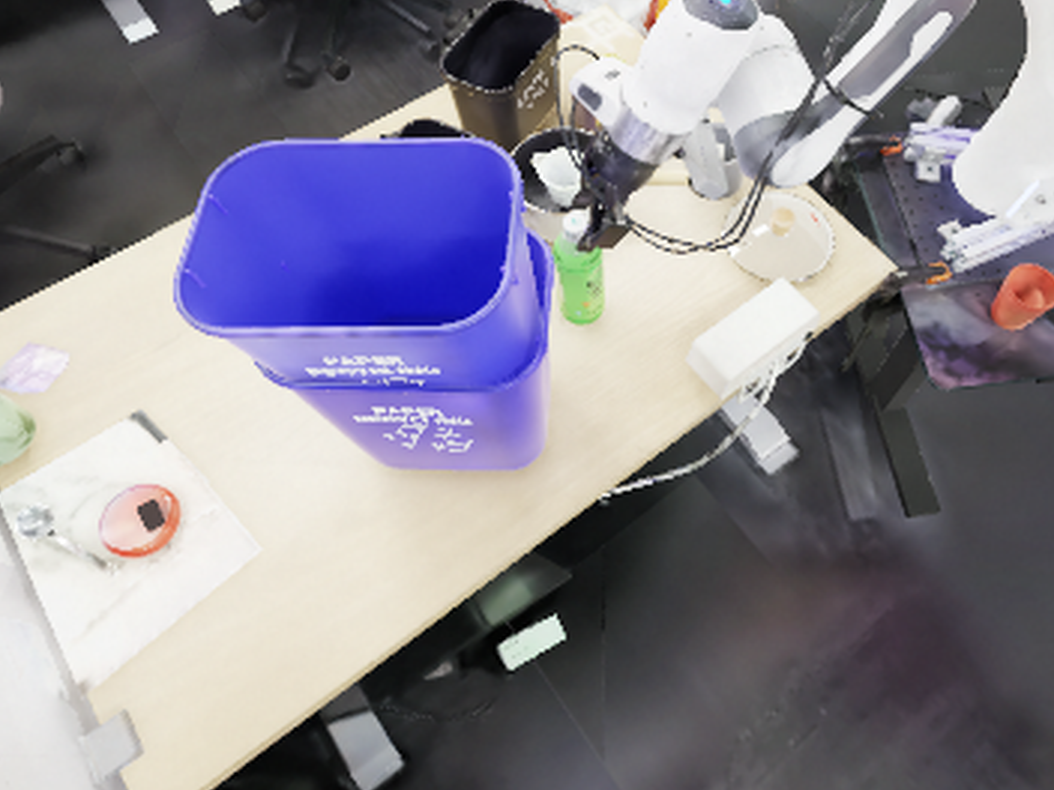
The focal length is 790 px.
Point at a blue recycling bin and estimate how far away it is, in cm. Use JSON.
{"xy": [378, 255], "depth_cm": 86.9}
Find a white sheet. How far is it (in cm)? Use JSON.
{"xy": [103, 468], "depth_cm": 101.2}
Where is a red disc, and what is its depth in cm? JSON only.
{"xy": [124, 534], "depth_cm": 95.5}
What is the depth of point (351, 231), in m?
0.83
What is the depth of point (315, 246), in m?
0.84
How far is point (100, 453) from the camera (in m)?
1.02
